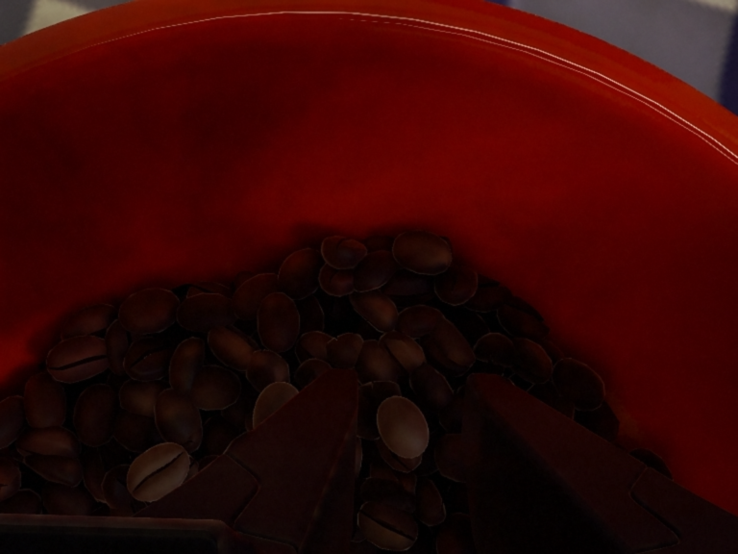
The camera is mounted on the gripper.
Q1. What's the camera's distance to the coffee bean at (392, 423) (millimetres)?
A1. 118

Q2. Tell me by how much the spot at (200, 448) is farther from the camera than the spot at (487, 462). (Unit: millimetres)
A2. 32

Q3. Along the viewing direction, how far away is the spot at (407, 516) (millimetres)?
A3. 122

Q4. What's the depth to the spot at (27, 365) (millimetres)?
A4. 127

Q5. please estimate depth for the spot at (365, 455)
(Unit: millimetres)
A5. 129

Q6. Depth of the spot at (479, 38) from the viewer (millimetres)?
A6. 93

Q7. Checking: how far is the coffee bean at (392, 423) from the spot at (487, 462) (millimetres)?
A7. 26

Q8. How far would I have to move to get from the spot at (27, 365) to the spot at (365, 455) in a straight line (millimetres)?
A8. 56

